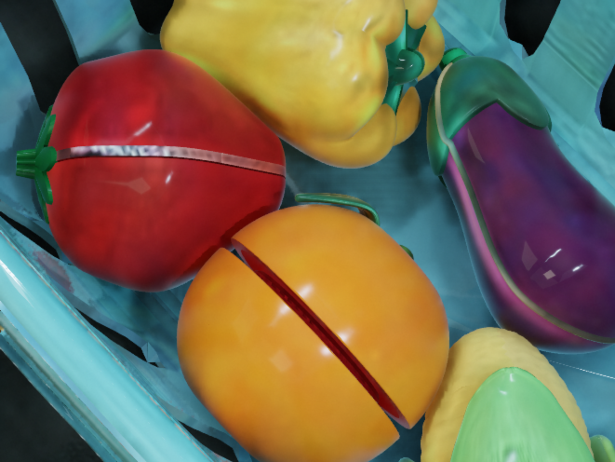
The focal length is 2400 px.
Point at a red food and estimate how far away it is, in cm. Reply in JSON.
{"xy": [103, 121], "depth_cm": 52.0}
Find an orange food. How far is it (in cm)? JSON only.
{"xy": [323, 424], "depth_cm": 50.5}
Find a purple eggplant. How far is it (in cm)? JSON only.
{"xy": [572, 295], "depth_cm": 52.6}
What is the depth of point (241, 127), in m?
0.533
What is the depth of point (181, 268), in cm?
53.0
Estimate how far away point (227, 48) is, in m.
0.546
